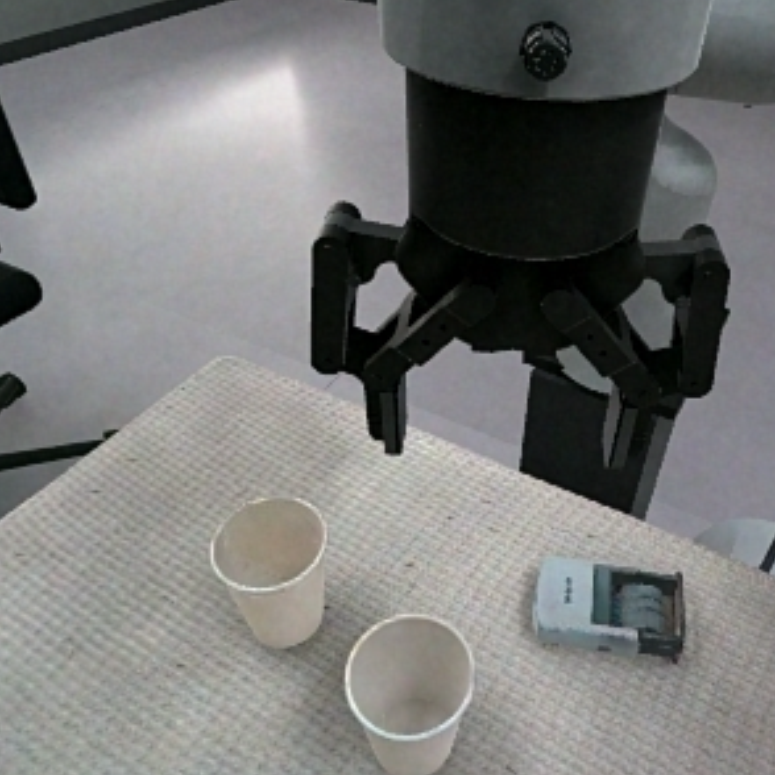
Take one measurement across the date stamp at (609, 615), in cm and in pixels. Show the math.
Physical size: about 6.7 cm
Edges: (605, 653), (615, 561)
Apparent size = sqrt((615 - 605)^2 + (653 - 561)^2) = 93 px
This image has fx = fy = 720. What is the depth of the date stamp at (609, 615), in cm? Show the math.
Depth = focal length * physical size / apparent size = 720 * 6.7 / 93 = 51.9 cm
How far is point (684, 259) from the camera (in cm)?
23.8
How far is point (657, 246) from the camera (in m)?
0.241
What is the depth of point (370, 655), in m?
0.435
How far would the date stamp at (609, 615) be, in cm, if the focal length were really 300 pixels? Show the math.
Depth = focal length * physical size / apparent size = 300 * 6.7 / 93 = 21.6 cm
